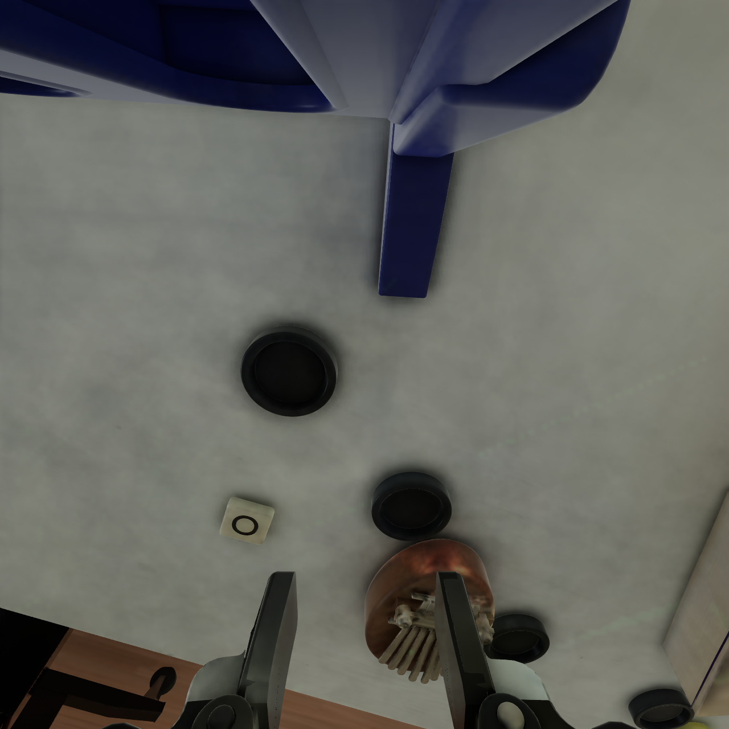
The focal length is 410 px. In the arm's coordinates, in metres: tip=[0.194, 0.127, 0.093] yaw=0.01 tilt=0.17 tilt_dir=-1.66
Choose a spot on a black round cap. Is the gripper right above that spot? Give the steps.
Black round cap: pixel (413, 492)
Spot straight below the gripper: (367, 491)
Gap right in the picture ≈ 0.017 m
Gap up in the picture ≈ 0.004 m
Picture right, in the arm's axes = (cos(yaw), sin(yaw)) = (cos(0.01), sin(0.01)) = (1.000, 0.010)
Picture up, in the arm's axes = (-sin(yaw), cos(yaw)) = (-0.010, 1.000)
Move = gap right · picture right + gap up · picture up = 0.017 · (1.000, 0.010) + 0.004 · (-0.010, 1.000) = (0.017, 0.004) m
New position = tip + move = (0.194, 0.127) + (0.017, 0.004) = (0.211, 0.131) m
Length of the move = √(0.017² + 0.004²) = 0.017 m
Lined up (within 0.02 m)? 0.017 < 0.02, so yes
